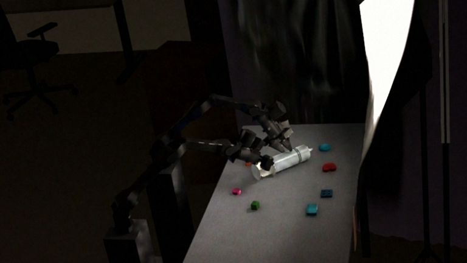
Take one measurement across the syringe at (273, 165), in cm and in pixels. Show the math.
Physical size ≈ 27.4 cm
Endpoints: (253, 173), (309, 151)
Size in pixels = √((309 - 253)² + (173 - 151)²) = 60 px
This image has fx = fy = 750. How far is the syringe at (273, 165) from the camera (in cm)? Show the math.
Depth = focal length · physical size / size in pixels = 750 · 27.4 / 60 = 342.5 cm
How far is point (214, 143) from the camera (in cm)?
308.3
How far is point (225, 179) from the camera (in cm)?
332.7
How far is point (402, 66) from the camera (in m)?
2.78
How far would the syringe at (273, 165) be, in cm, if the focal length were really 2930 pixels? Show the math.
Depth = focal length · physical size / size in pixels = 2930 · 27.4 / 60 = 1338.0 cm
